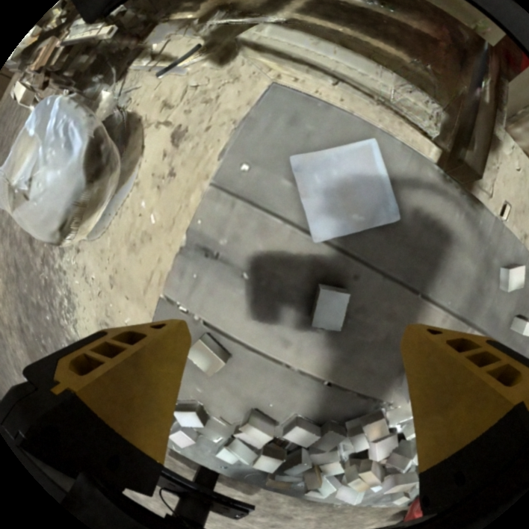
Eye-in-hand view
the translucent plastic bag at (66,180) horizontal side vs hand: left
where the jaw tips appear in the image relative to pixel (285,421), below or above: above
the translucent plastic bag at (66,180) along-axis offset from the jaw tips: 130 millimeters
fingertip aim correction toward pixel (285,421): left: 7 millimeters and down: 204 millimeters
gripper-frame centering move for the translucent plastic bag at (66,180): left: 284 millimeters and up: 69 millimeters
